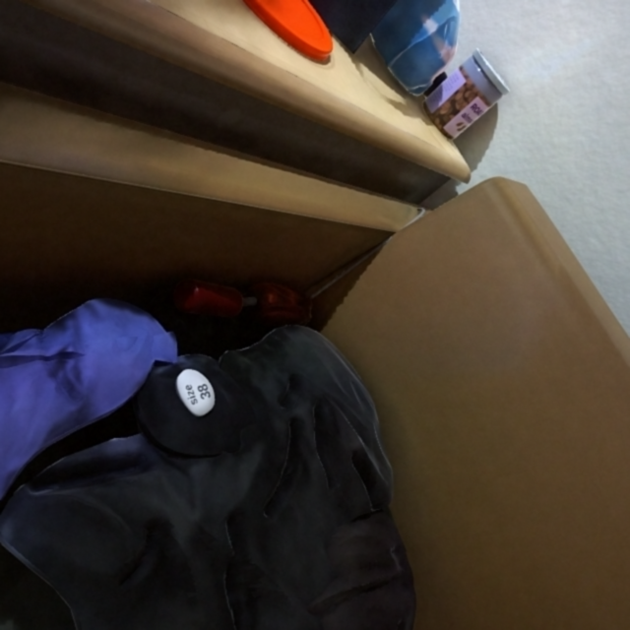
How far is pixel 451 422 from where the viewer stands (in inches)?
21.49

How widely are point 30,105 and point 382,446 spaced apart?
1.574ft

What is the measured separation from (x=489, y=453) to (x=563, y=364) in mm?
136

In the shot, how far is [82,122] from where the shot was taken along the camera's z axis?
31.2 cm

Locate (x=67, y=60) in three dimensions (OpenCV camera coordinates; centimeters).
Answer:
(-18.1, -18.6, 31.7)

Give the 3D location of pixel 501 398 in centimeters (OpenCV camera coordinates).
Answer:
(22.6, 10.1, 52.6)

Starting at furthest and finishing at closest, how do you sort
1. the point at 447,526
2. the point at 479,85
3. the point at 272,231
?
the point at 479,85 → the point at 447,526 → the point at 272,231

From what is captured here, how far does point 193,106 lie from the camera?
0.401 metres

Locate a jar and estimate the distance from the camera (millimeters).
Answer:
[462,100], 697 millimeters

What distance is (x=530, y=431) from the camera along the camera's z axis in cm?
51.1

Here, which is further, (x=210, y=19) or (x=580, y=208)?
(x=580, y=208)

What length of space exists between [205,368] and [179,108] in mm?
242

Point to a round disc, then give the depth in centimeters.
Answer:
[309, 33], 49.1 centimeters

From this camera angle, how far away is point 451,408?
54.7cm

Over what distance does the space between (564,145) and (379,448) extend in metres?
0.563

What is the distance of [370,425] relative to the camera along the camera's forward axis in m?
0.516

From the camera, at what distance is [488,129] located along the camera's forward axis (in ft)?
2.510

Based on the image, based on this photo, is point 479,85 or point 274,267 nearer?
point 274,267

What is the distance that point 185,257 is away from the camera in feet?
1.429
